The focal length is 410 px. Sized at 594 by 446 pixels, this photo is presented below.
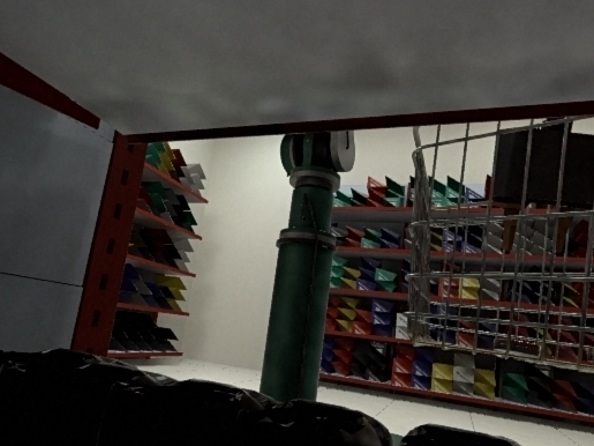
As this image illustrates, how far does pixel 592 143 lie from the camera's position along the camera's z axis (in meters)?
0.54

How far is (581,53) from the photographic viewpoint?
12.06 inches

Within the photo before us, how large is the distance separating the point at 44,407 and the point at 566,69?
42.8 centimetres

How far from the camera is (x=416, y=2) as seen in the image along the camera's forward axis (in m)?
0.29

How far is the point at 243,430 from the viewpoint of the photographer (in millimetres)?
185

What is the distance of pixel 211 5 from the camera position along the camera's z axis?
314 mm

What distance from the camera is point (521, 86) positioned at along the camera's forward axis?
349mm

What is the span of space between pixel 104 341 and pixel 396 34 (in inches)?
20.21

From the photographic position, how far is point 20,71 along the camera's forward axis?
426mm

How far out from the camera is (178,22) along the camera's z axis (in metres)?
0.34

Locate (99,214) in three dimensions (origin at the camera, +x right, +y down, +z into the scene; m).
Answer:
(-0.263, -0.004, 0.557)

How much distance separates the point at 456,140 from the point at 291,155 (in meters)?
0.57

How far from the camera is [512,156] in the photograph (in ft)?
1.75

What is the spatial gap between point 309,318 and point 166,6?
2.199ft

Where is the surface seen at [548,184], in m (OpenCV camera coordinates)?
(0.332, -0.044, 0.542)

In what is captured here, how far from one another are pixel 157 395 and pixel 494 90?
34.8 cm

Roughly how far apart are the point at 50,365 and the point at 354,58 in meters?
0.35

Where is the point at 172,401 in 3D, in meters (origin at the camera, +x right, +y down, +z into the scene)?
(-0.067, 0.098, 0.211)
